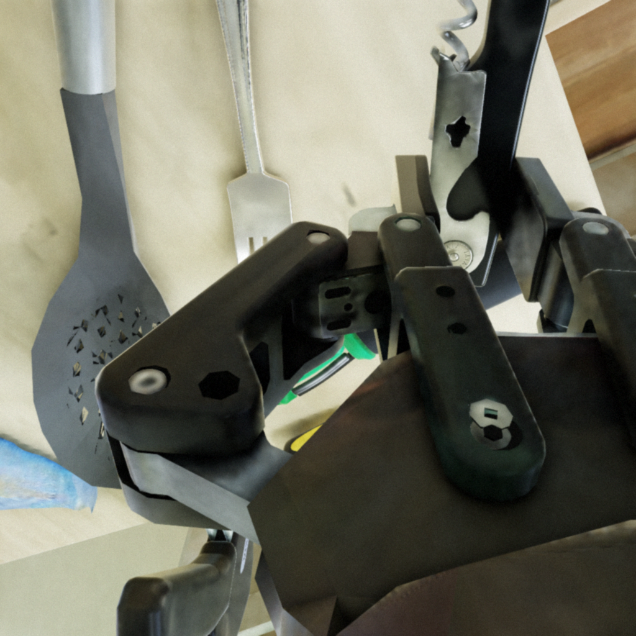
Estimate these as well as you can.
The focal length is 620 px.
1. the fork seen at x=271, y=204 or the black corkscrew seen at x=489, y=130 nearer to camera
black corkscrew
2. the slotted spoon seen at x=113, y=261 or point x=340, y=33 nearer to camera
point x=340, y=33
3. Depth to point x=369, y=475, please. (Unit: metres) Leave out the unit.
0.077
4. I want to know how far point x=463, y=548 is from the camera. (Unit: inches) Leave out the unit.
2.7
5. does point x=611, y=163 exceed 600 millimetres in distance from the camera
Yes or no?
yes
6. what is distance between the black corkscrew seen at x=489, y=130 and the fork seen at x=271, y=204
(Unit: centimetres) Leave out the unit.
11.6
